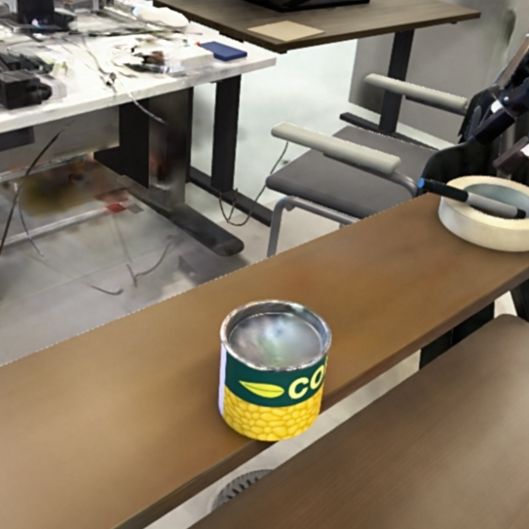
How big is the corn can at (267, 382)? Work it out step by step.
Physical span ≈ 8.4 cm
Edges: (258, 439), (281, 300)
Apparent span = √((281 - 258)² + (439 - 300)²) = 141 px
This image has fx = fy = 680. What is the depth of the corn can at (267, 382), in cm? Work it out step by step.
Distance from the camera = focal length · physical span / apparent span = 680 · 8.4 / 141 = 40.5 cm
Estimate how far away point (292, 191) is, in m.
1.495
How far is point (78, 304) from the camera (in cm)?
179.4
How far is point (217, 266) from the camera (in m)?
2.037
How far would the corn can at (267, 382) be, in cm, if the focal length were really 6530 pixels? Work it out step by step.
Distance from the camera = focal length · physical span / apparent span = 6530 · 8.4 / 141 = 389.0 cm
